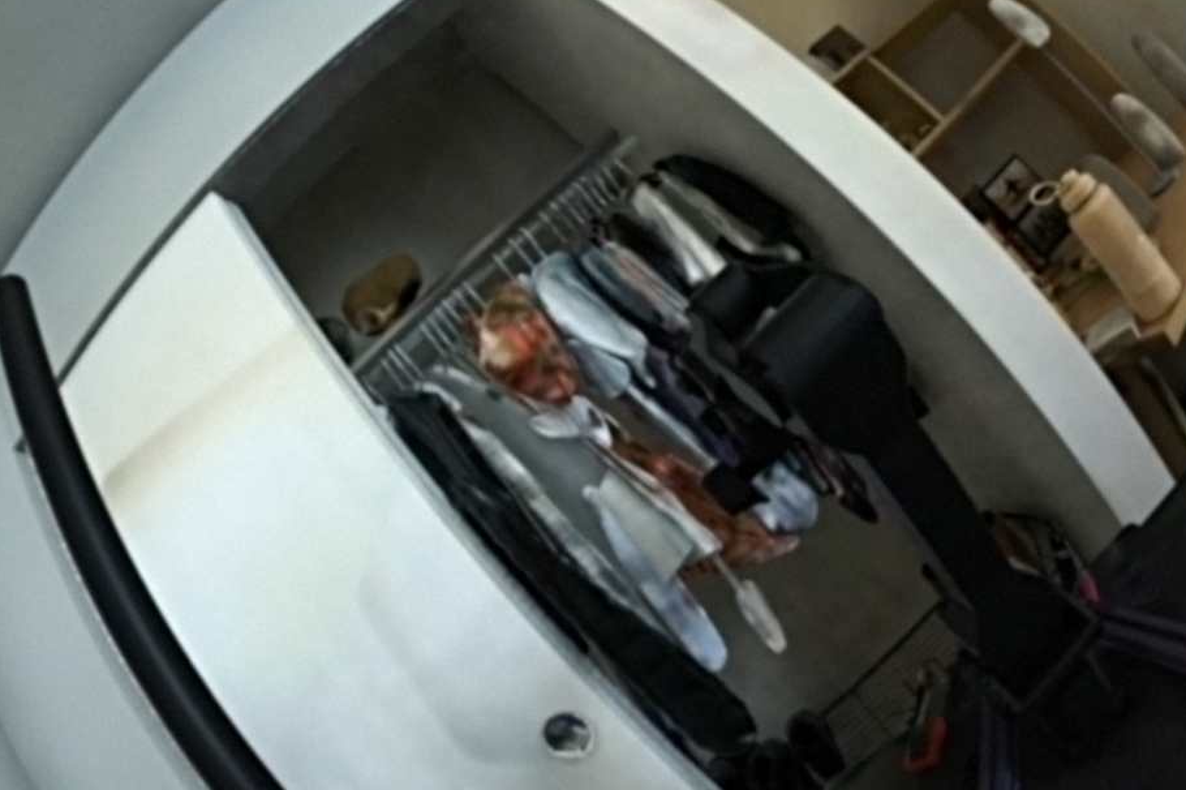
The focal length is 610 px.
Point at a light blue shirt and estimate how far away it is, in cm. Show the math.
Position in the image: (593, 316)
Edge pixels: (582, 375), (639, 331)
Span in pixels = sqrt((639 - 582)^2 + (375 - 331)^2) = 72 px
Real span: about 11.2 cm
Depth = focal length * real span / span in pixels = 610 * 11.2 / 72 = 94.9 cm
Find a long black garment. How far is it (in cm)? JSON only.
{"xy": [665, 694], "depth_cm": 71.7}
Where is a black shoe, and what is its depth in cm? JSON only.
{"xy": [819, 746], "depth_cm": 83.4}
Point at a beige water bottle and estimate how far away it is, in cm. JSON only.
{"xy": [1124, 258], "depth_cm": 63.1}
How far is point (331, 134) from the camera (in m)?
1.622
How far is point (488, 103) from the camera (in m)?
1.683
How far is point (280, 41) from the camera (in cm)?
96.7
